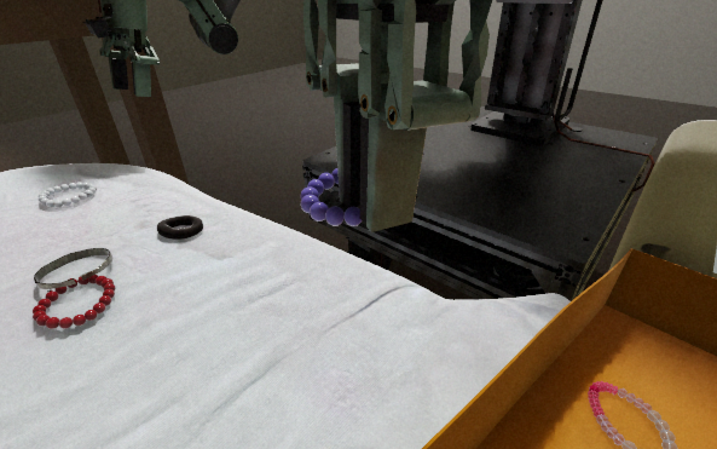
Query: Which of these is closer to the viewer: the light grey bead bracelet at pixel (74, 185) or the red bead bracelet at pixel (110, 287)? Answer in a sentence.
Result: It looks like the red bead bracelet is nearer.
Query: Camera-to-metal cuff bangle at pixel (85, 254) range (centimeters)? Tell me briefly.
Result: Estimated at 38.9 cm.
Query: How far is pixel (1, 327) from where the picture was taken (centimeters)? Tell me briefly.
Result: About 31.2 cm from the camera.
Query: Camera distance of the thick dark ring at pixel (166, 228) (centimeters)? Tell me briefly.
Result: Around 41.6 cm.
Query: ok so pixel (113, 327) and the purple bead bracelet at pixel (336, 218), which one is further away from the camera in this shot
Answer in a sentence.
Result: That's pixel (113, 327).
Query: Between pixel (206, 213) and pixel (352, 248), which is further from where the shot was taken? Answer in a sentence.
Result: Pixel (352, 248) is the more distant one.
Query: What distance is pixel (94, 260) from the camera at (centimeters)? Answer in a sentence.
Result: The camera is 38.4 cm from pixel (94, 260).
Query: Estimate the distance from the camera to pixel (526, 247). In centimeters, please. Tell me briefly.
Result: Estimated at 51.6 cm.
